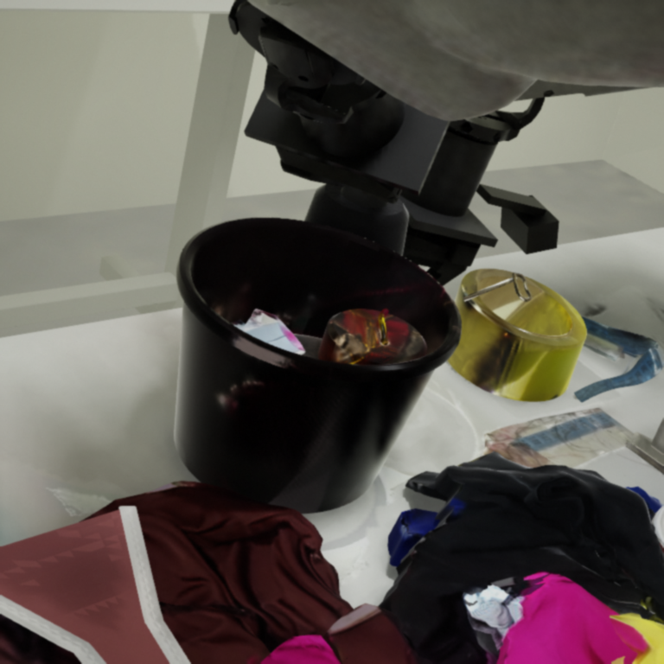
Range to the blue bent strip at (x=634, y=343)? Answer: About 93.6 centimeters.
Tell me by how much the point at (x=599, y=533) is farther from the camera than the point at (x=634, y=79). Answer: About 30.4 centimeters.
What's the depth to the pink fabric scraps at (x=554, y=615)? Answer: About 56.9 centimeters.
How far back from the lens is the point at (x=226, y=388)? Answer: About 62.5 centimeters.
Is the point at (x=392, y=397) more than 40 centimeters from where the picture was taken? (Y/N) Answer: Y.
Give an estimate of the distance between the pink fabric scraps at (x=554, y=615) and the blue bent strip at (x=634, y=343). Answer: About 40.7 centimeters.
